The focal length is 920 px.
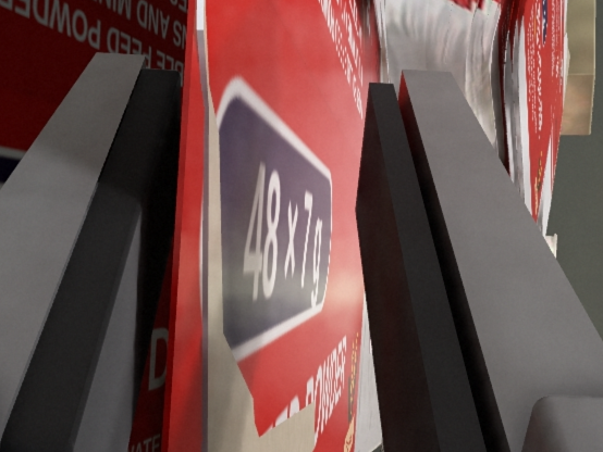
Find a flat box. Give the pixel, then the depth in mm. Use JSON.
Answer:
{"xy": [549, 93], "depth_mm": 638}

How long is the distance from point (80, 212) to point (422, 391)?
0.074 ft

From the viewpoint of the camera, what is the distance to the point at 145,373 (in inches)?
7.44

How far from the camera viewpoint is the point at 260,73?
0.079m

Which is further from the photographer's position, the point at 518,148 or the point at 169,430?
the point at 518,148

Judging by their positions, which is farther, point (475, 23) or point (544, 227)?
point (544, 227)

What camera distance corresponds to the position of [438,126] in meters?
0.068

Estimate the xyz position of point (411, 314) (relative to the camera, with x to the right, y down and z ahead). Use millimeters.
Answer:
(6, 5, 49)

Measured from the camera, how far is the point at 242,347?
0.077 metres

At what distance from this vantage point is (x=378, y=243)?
2.54 inches

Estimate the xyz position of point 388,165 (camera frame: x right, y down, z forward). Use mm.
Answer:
(6, -4, 63)

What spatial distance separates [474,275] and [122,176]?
23 millimetres

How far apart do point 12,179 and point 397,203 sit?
2.4 centimetres

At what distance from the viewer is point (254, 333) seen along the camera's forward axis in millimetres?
83

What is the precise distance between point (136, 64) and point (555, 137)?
708 millimetres

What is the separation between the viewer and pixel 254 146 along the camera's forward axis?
77 millimetres

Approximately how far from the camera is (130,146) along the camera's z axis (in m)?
0.063

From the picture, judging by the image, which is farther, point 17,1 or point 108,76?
point 17,1
